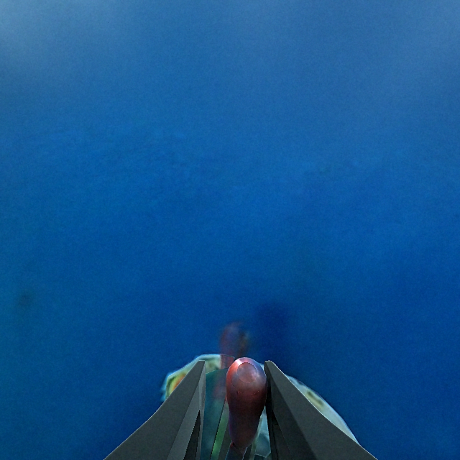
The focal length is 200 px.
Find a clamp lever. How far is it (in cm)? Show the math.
Pixel: (250, 386)
Opposite edges: (228, 408), (263, 408)
Size in the image = 263 − 228 = 35 px
Actual size ≈ 1.2 cm
Depth = focal length × actual size ÷ size in the image = 200 × 1.2 ÷ 35 = 6.9 cm
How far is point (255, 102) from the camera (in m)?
0.136
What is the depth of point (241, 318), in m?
0.123
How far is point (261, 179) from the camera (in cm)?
12.9
